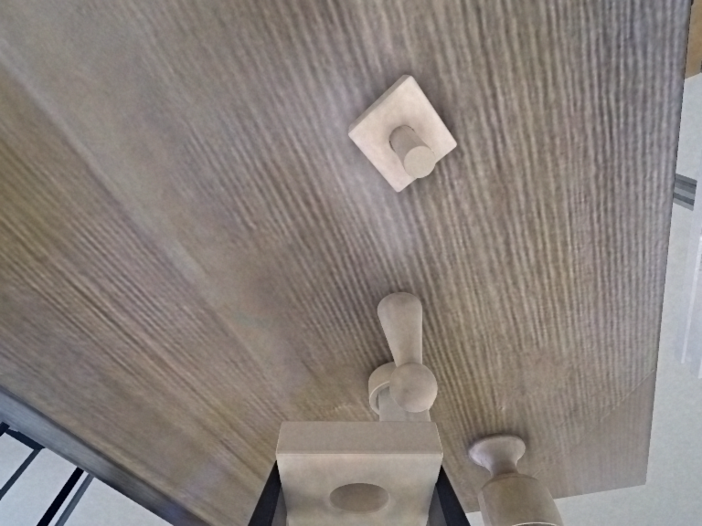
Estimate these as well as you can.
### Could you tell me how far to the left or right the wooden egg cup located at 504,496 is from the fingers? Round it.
9 centimeters right.

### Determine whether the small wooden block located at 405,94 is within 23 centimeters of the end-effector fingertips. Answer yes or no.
Yes.

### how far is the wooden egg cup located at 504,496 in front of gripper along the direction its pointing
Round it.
7 centimeters.

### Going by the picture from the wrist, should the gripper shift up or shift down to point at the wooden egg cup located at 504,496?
Down.

